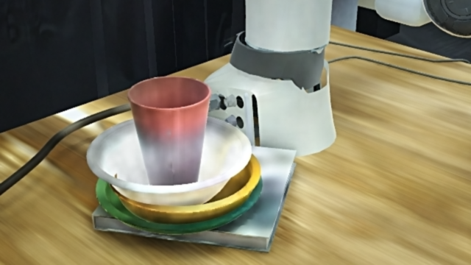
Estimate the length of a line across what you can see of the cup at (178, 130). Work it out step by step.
True span ≈ 7.2 cm
Endpoints: (136, 130), (205, 130)
Span in pixels = 205 - 136 = 69 px
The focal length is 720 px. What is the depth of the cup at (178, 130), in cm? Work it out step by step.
Distance from the camera = focal length × true span / span in pixels = 720 × 7.2 / 69 = 75.1 cm
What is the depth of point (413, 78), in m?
1.199
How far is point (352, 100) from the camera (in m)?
1.119
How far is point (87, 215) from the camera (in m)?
0.829
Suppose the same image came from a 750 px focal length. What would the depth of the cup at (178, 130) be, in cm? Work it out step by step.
Distance from the camera = focal length × true span / span in pixels = 750 × 7.2 / 69 = 78.3 cm
